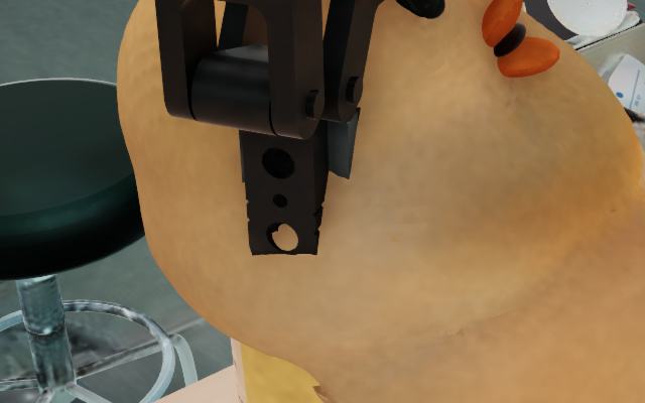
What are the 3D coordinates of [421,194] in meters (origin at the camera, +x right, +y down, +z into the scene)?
(0.018, -0.001, 0.261)

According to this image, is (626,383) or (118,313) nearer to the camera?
(626,383)

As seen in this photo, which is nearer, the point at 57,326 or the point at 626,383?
the point at 626,383

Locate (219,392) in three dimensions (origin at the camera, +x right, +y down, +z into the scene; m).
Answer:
(-0.049, 0.091, 0.677)

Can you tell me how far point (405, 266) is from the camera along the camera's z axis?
0.262 m

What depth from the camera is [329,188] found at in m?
0.263

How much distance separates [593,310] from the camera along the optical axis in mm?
272

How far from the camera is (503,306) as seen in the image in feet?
0.890

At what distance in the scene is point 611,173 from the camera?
0.957 ft

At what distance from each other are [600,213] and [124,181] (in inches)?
44.53

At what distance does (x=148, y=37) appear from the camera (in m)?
0.288

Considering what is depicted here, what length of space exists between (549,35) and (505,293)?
2.76 inches

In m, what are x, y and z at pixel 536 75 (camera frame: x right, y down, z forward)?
(0.045, -0.027, 0.297)

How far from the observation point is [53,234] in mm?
1343

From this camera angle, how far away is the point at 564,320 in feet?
0.887

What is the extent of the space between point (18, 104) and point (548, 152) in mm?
1326

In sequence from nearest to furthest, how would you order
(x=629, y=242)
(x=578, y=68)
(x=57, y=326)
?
(x=629, y=242)
(x=578, y=68)
(x=57, y=326)

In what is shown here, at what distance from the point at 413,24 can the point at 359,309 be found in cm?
5.5

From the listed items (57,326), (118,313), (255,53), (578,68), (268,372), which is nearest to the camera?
(255,53)

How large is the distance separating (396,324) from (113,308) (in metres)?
1.497

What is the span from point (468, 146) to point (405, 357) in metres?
0.042

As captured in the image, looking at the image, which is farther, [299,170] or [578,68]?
[578,68]

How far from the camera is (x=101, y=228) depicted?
136.3 centimetres
